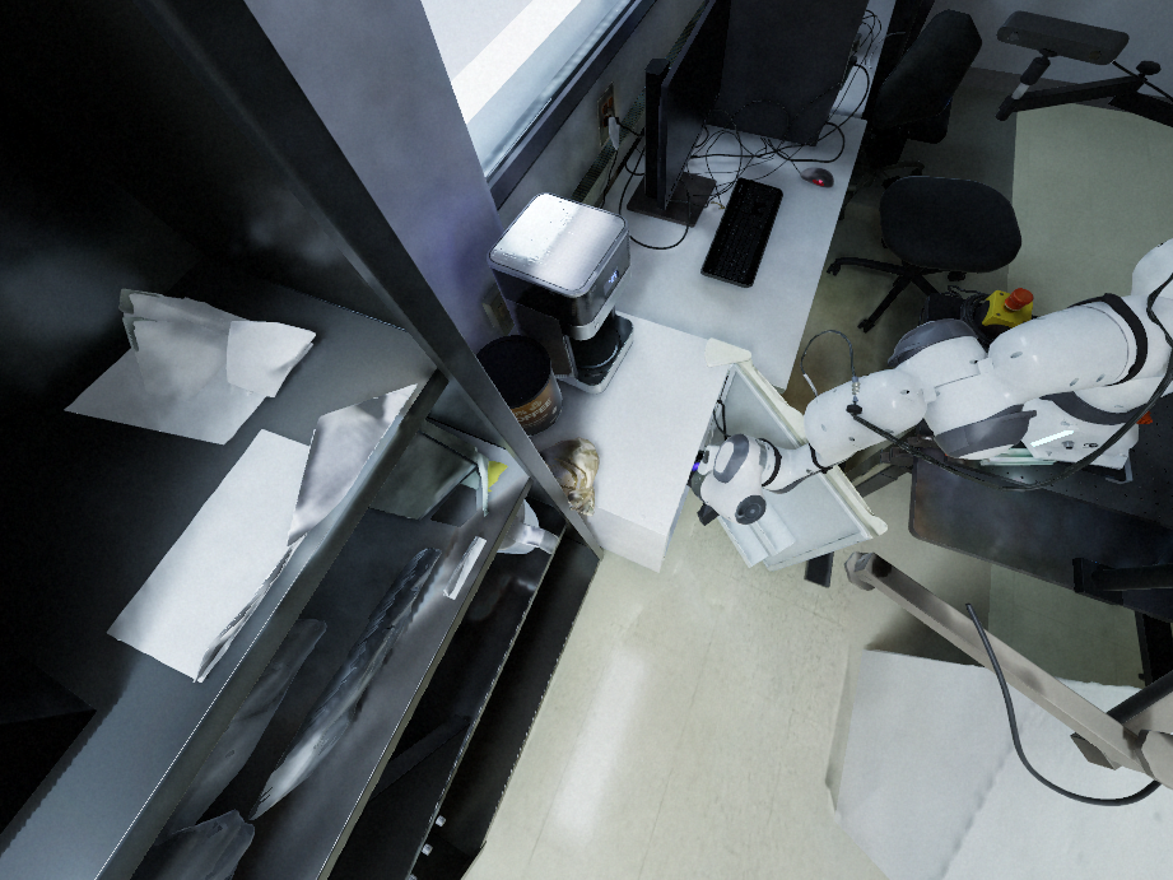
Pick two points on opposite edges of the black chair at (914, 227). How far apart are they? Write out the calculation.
Physical size ≈ 47.7 cm
Edges: (890, 178), (936, 272)
Apparent size = √((936 - 890)² + (272 - 178)²) = 105 px
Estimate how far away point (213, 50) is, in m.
0.159
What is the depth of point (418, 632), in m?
0.558
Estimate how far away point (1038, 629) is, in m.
1.493
